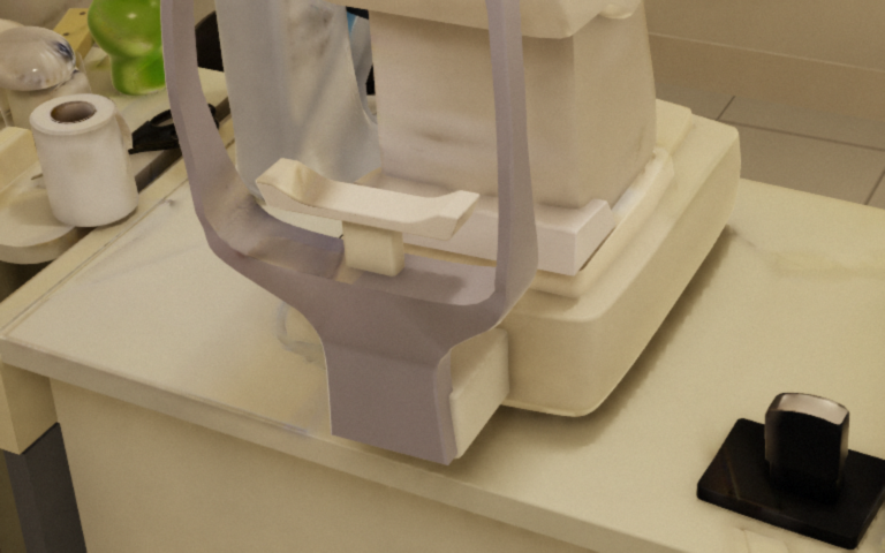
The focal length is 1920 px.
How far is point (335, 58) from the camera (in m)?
1.745
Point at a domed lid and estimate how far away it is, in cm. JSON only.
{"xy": [25, 53], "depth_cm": 185.3}
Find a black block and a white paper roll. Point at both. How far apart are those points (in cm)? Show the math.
Black block: at (817, 442), depth: about 136.1 cm
White paper roll: at (84, 175), depth: about 174.3 cm
Difference across the image: about 62.8 cm
Depth difference = 174.3 - 136.1 = 38.2 cm
Straight-line distance = sqrt(difference across the image^2 + depth difference^2) = sqrt(62.8^2 + 38.2^2) = 73.5 cm
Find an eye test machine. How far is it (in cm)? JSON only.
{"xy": [469, 303], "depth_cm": 126.9}
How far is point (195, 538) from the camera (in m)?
1.744
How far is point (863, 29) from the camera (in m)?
3.441
